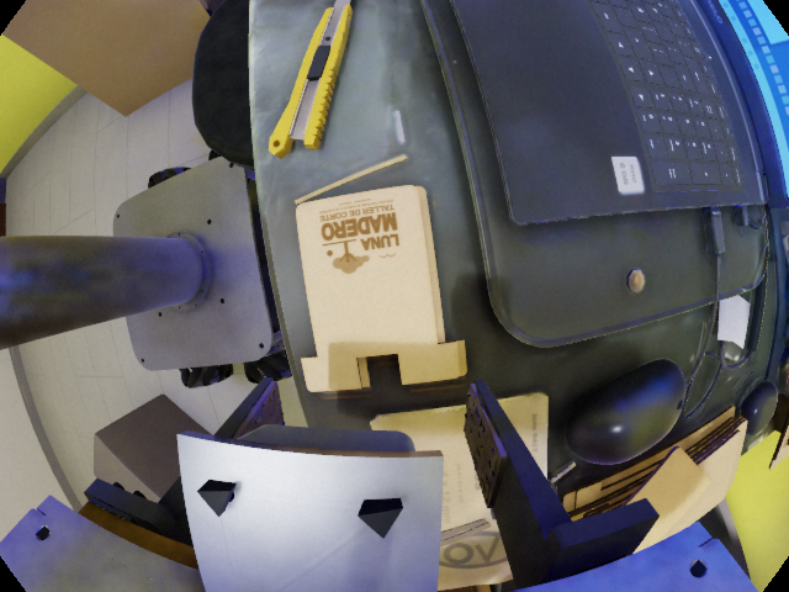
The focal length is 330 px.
Compared with the jaws, is pixel (600, 207) on the left or the right?
=> right
For the fingers to point straight at the white paper scrap at pixel (732, 323), how much horizontal and vertical travel is needed? In cm, please. Round it.
=> right 26, up 2
Is the black computer mouse at pixel (661, 394) to the gripper's left or to its right?
=> right
How far must the arm move sideways so the gripper is aligned with the yellow utility knife at pixel (294, 119)? In cm, please. Round it.
=> left 5
Ignoring left-right and up-down, how far ahead of the fingers along the tool axis is the white paper scrap at pixel (732, 323)? In cm, please. Round it.
=> 3
Relative to my fingertips, how far to the side is pixel (587, 220)? In cm, please. Round it.
=> right 11
What is the current distance between the fingertips and pixel (474, 102)? In cm, please. Round it.
=> 16
By how much should the gripper move forward to bring its tips level with the yellow utility knife at pixel (294, 119)? In cm, please. Round it.
=> 7
